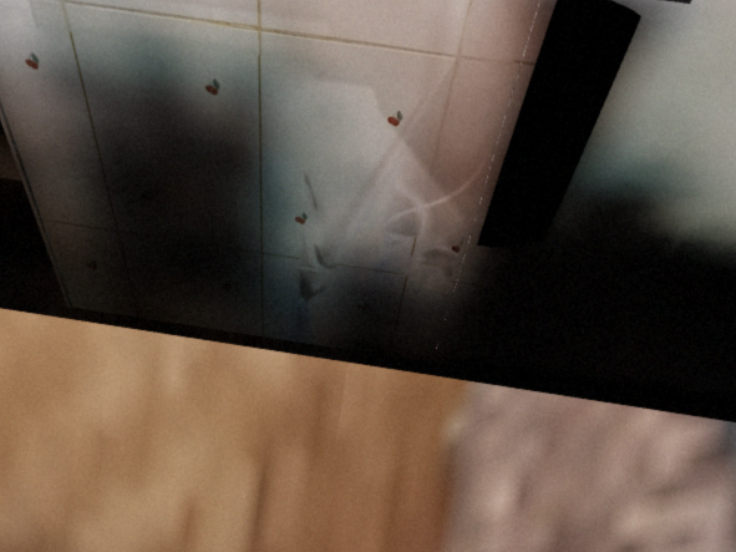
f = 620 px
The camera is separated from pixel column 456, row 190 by 122.6 centimetres.
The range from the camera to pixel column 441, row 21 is 98.8 centimetres.
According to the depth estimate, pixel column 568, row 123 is 109.7 centimetres from the camera.
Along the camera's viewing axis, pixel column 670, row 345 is 149.4 centimetres out.
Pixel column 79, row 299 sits 159.8 centimetres from the camera.
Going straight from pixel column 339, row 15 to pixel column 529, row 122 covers 38.4 centimetres.
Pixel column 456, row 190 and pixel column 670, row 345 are 69.3 centimetres apart.
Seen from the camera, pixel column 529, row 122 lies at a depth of 110.3 centimetres.
